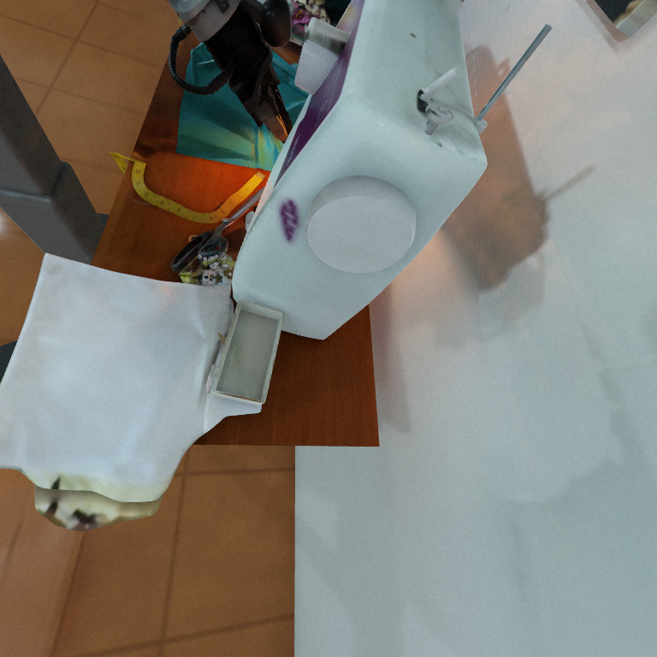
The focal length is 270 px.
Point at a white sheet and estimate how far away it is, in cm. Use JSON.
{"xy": [90, 392], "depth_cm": 26.4}
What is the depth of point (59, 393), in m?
0.255
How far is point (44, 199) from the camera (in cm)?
53.3
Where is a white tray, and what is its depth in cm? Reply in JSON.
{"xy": [256, 358], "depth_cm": 33.1}
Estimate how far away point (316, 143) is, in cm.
16.3
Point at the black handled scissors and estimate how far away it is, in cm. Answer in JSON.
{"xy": [208, 245], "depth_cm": 38.1}
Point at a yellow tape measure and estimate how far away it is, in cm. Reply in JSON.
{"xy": [167, 206], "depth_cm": 42.2}
